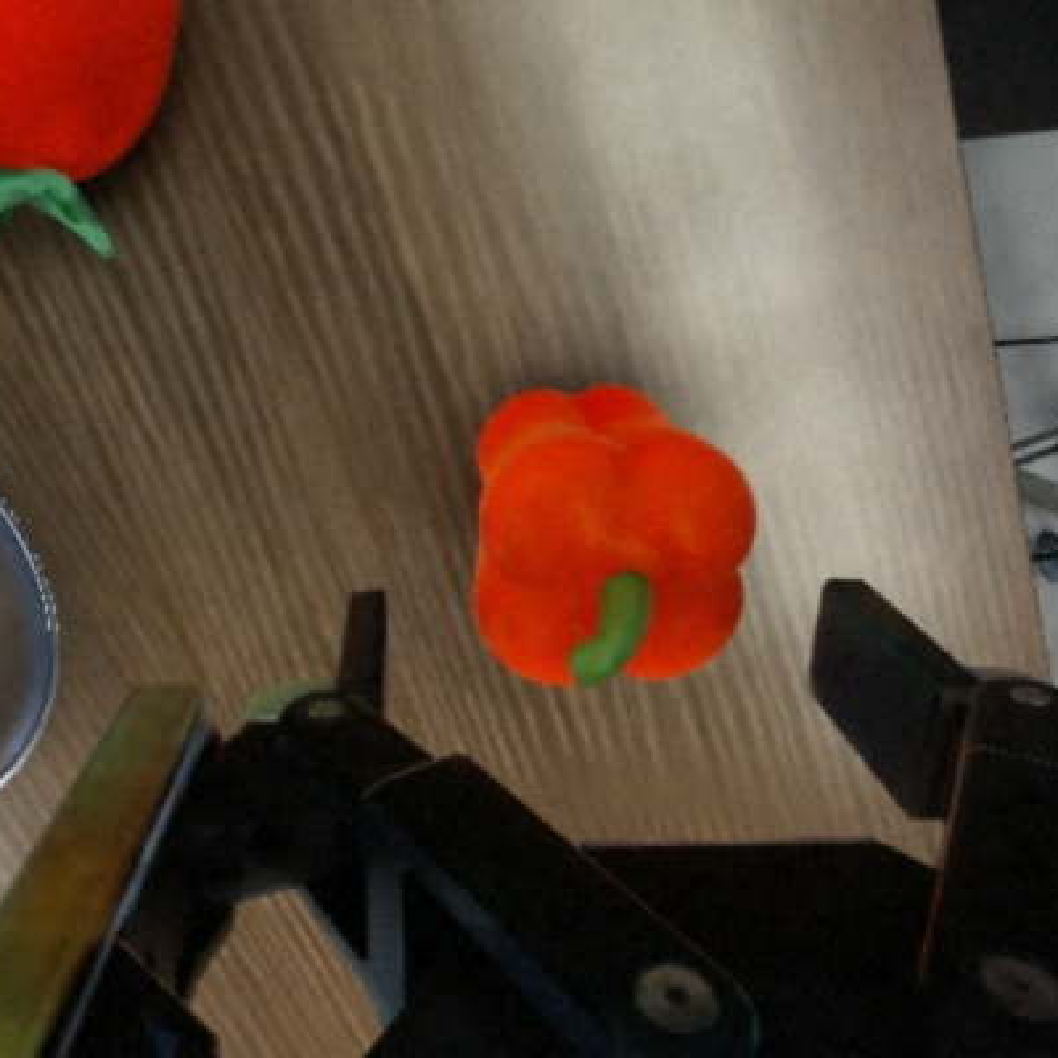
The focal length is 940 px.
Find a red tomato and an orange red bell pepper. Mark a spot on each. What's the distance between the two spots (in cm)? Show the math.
Red tomato: pixel (67, 115), depth ≈ 14.3 cm
Orange red bell pepper: pixel (585, 506), depth ≈ 14.3 cm
Difference across the image ≈ 9.9 cm
Depth difference = 14.3 - 14.3 = 0.0 cm
Total distance = √(difference across the image² + depth difference²) = √(9.9² + 0.0²) = 9.9 cm
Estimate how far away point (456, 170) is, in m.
0.18
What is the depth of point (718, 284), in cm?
18.9
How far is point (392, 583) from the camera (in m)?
0.21
